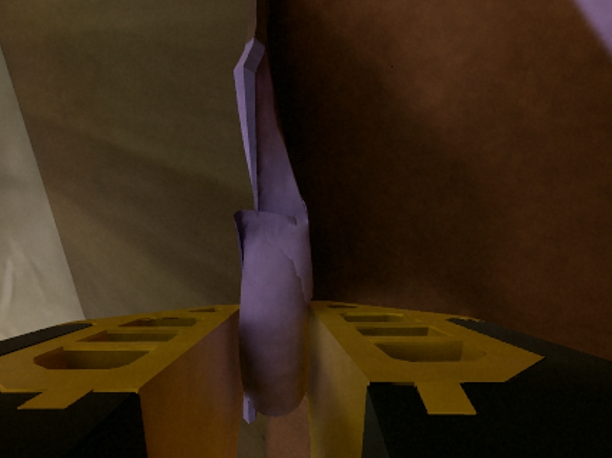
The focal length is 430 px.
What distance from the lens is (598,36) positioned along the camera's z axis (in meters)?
0.074

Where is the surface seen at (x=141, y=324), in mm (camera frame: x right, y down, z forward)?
(-28, 16, 71)

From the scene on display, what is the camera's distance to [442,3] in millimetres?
90

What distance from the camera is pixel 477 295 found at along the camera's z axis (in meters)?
0.107

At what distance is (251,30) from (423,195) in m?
0.056

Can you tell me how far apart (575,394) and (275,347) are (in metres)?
0.046

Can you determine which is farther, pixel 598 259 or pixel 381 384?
pixel 598 259

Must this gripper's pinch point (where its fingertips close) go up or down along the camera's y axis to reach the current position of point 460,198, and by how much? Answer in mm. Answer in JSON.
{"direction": "up", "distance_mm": 31}

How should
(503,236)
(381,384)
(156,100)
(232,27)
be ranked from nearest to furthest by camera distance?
(381,384)
(503,236)
(232,27)
(156,100)

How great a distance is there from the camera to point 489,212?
0.097 meters

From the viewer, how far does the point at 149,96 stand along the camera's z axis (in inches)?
8.12

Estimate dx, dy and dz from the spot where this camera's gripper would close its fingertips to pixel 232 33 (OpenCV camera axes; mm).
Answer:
(-19, -91, 51)

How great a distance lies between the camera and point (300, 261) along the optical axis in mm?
75

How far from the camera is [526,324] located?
100mm

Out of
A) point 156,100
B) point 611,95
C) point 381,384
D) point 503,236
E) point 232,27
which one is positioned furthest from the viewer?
point 156,100

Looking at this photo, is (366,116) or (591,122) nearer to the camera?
(591,122)

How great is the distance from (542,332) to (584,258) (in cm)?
2.1

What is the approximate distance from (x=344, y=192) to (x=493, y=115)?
1.84 inches

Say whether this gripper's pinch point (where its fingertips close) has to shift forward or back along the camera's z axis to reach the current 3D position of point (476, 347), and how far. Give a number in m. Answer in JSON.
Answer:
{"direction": "back", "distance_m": 0.048}

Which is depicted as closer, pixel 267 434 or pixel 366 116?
pixel 366 116

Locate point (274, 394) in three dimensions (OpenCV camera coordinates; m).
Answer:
(-0.006, 0.029, 0.075)

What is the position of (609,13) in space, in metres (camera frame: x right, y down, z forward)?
(0.049, -0.035, 0.072)

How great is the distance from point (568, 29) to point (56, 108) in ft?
1.143

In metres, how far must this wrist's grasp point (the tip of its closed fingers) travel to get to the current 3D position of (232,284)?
0.115

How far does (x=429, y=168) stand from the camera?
0.104m

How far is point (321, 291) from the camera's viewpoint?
14.8 centimetres
